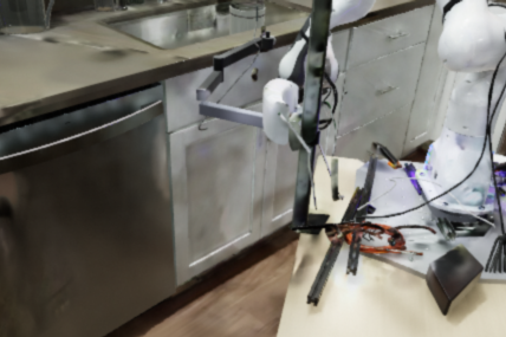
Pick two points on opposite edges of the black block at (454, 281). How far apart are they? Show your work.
Actual size ~ 8.3 cm
Edge pixels: (434, 260), (466, 293)
Apparent size = sqrt((466 - 434)**2 + (293 - 260)**2) = 46 px
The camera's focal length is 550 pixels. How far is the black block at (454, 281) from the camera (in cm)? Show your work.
Depth = focal length * actual size / apparent size = 550 * 8.3 / 46 = 99.2 cm
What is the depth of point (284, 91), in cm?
111.8
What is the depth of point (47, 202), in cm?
141.0
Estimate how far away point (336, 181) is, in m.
1.106
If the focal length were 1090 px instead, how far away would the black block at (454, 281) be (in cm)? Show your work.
Depth = focal length * actual size / apparent size = 1090 * 8.3 / 46 = 196.7 cm
